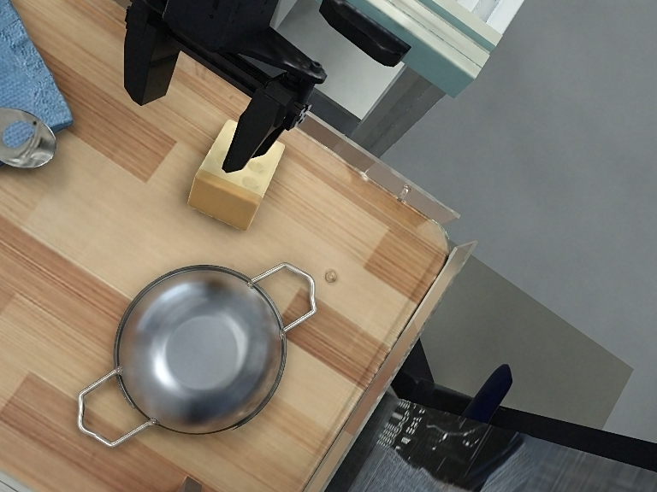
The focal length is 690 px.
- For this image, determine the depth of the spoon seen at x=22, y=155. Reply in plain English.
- Its depth is about 14.5 inches.
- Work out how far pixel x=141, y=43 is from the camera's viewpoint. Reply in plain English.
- 12.4 inches or so.
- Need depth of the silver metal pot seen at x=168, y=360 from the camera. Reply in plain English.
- Looks like 13.7 inches.
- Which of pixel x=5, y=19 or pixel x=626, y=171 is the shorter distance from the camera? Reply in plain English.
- It looks like pixel x=5, y=19 is nearer.
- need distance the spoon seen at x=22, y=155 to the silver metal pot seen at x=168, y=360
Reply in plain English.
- It comes to 5.4 inches.
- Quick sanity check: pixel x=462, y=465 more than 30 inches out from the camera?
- No.
